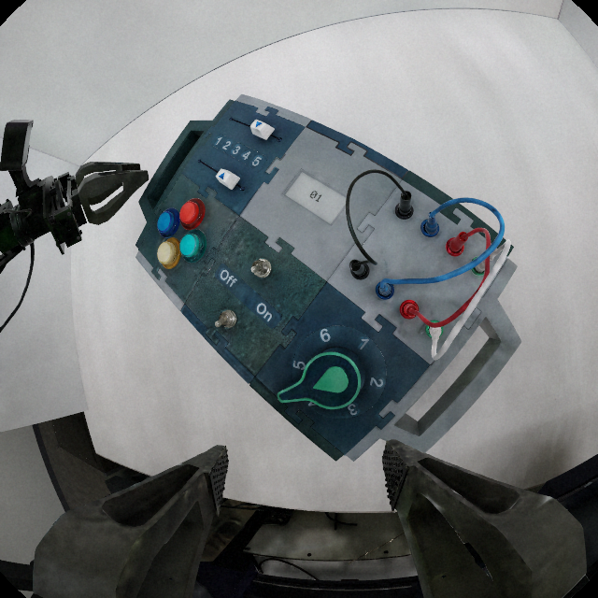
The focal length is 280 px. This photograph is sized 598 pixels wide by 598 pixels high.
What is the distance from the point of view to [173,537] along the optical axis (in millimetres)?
61

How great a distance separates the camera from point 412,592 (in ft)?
0.667

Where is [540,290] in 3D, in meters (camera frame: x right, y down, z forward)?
(0.258, -0.009, 0.220)

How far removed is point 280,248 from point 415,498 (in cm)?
19.5

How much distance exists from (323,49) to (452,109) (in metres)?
0.217

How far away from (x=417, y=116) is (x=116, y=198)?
0.355 metres

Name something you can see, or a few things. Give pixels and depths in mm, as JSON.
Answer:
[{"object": "blue patch cable", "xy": [426, 280], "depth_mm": 115}, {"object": "black patch cable", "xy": [358, 263], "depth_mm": 169}, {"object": "red patch cable", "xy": [444, 321], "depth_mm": 123}, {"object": "white patch cable", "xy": [476, 297], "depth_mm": 98}]

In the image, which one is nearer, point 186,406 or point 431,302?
point 431,302

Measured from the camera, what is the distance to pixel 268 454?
0.321 meters

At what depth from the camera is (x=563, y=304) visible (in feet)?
0.682

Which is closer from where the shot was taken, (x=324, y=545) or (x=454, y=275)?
(x=454, y=275)

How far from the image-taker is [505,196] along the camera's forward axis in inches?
9.16

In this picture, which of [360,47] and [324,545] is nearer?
[360,47]

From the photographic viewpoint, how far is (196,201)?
0.819ft

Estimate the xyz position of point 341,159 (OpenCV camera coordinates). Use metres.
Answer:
(0.035, -0.114, 0.207)

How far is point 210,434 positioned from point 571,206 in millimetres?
556

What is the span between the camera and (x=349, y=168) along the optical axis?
0.204 meters

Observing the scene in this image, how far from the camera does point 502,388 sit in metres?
0.232
